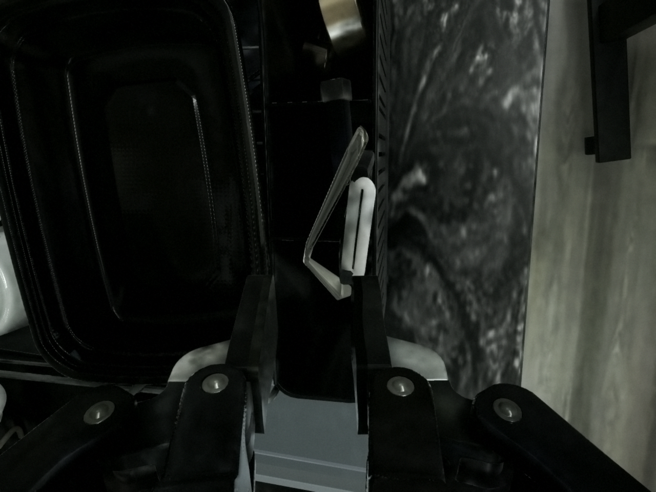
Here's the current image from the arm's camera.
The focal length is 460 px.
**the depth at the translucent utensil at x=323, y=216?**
Somewhere near 21.8 cm.

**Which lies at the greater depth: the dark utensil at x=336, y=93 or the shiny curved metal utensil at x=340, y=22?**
The shiny curved metal utensil is further.

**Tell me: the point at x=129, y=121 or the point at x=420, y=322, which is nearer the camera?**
The point at x=129, y=121 is closer.

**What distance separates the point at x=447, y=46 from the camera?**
Roughly 36.2 cm.

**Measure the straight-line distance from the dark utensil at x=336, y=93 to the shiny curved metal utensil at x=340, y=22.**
8.8 cm or so.

